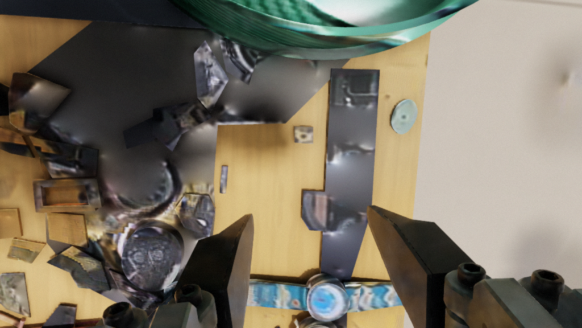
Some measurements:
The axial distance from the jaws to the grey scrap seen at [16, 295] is 0.07 m.
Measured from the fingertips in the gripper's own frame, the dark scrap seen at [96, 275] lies 0.13 m to the left, 0.07 m down and 0.07 m forward.
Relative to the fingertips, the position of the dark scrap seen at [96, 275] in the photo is lower.
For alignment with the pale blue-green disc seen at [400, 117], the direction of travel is right.
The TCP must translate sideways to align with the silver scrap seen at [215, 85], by 0.05 m to the left.
